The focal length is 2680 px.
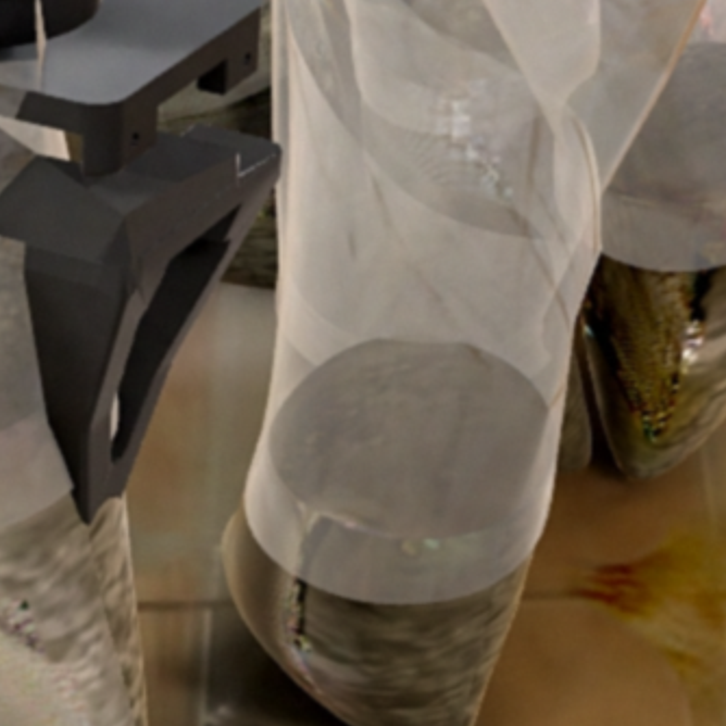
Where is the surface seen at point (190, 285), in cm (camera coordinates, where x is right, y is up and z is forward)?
(-3.3, 1.5, 50.6)

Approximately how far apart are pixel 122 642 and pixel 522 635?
0.543ft

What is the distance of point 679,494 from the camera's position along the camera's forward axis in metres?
0.705

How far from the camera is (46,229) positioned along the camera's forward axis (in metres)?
0.455

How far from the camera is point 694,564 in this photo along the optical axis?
68.7 centimetres

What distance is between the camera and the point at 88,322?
46.3cm

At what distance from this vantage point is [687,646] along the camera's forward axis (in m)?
0.667

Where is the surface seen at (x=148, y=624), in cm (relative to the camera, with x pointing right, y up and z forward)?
(-5.4, -6.6, 67.8)

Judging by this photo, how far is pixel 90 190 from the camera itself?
0.451m

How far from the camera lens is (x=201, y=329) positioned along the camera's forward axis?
0.759 metres

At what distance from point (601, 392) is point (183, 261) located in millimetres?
214

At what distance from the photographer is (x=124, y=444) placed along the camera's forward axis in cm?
51.3

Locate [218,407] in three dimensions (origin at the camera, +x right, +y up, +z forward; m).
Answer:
(-0.040, -0.012, 0.735)

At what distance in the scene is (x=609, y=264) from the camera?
0.668 metres
